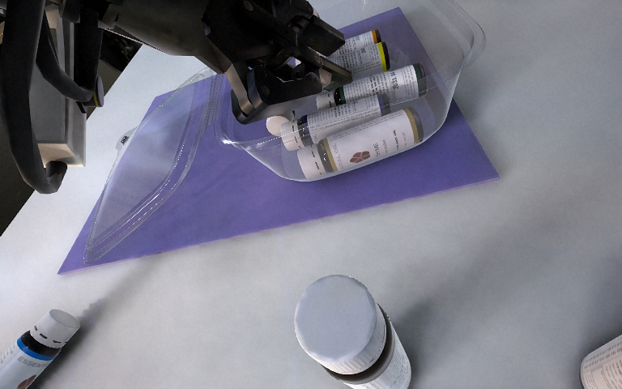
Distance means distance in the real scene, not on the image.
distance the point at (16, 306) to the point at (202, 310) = 7 in
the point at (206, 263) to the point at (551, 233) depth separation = 2 in
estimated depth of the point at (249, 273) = 7 in
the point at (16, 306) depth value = 9 in
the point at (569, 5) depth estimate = 9 in
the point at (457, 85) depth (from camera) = 9 in
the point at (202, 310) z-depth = 7 in
